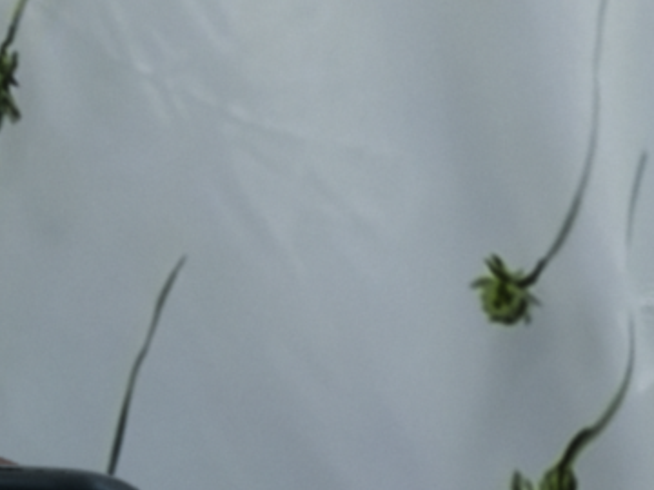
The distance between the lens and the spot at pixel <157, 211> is 98cm.
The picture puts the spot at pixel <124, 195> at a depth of 99cm.
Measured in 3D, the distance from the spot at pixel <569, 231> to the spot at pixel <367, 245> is 11cm.
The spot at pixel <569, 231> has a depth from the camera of 91cm.
